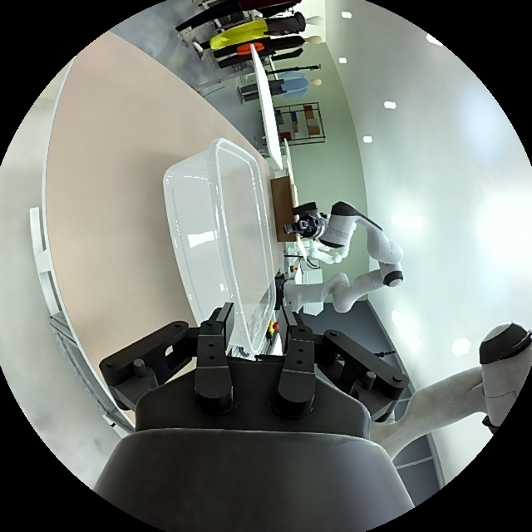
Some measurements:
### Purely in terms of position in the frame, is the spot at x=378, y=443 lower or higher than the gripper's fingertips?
lower

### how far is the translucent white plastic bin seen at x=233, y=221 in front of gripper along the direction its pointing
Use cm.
28.3

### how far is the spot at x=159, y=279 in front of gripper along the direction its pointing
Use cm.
9.2

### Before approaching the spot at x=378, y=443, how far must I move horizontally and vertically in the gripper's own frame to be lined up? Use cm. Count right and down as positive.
23.7, 33.0

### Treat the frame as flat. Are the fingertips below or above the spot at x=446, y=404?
above

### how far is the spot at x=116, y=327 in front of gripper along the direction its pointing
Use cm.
1.0

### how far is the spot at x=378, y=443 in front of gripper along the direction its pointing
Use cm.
1.9

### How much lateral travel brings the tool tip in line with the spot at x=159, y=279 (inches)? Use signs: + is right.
-5.2

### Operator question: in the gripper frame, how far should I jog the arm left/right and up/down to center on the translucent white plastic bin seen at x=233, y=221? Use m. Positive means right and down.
-0.054, -0.088

